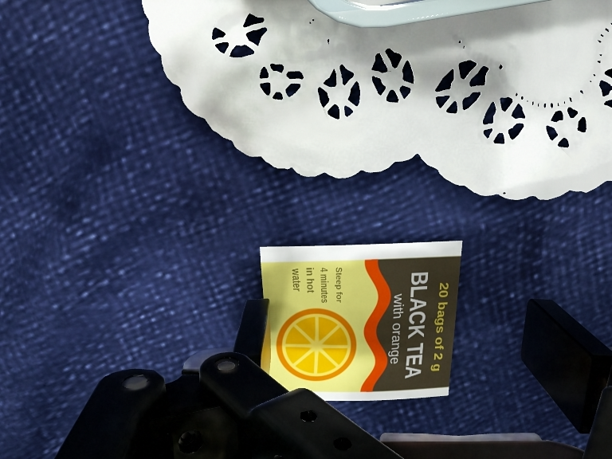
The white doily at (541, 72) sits 14.6 cm from the camera.
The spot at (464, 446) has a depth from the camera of 9.3 cm.
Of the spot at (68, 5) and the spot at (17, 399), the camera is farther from the spot at (17, 399).
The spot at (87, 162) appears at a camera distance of 15.3 cm.
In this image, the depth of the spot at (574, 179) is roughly 14.6 cm.
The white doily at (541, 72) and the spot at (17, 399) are 19.0 cm apart.
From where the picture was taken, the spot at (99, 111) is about 15.0 cm away.
